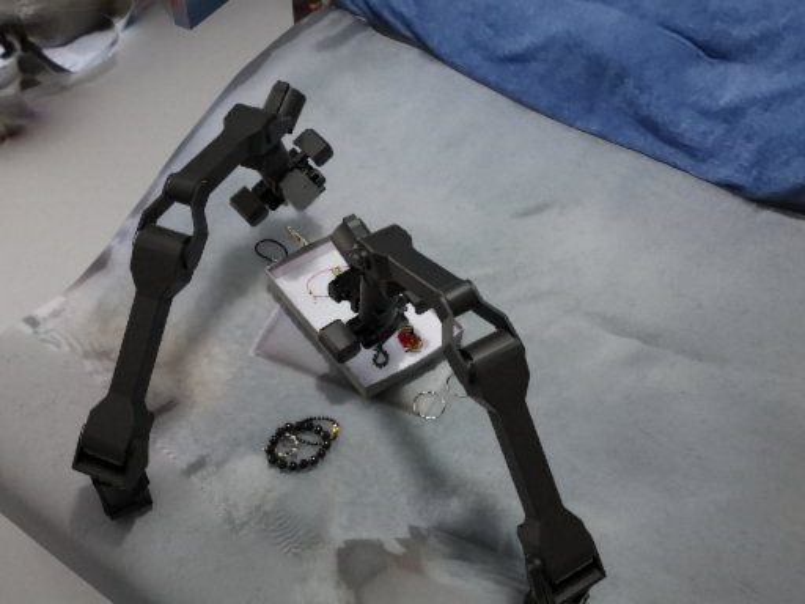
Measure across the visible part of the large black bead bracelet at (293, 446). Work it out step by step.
Actual span ~ 9.4 cm
Endpoints: (266, 446), (329, 446)
Span in the image = 329 - 266 = 63 px
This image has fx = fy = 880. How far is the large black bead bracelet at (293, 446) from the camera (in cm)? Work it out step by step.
Depth = focal length * actual span / span in the image = 880 * 9.4 / 63 = 131.3 cm
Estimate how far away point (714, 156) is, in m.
1.74
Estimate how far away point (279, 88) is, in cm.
134.9
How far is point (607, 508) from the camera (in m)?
1.27
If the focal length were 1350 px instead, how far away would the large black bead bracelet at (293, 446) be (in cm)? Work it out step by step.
Depth = focal length * actual span / span in the image = 1350 * 9.4 / 63 = 201.4 cm
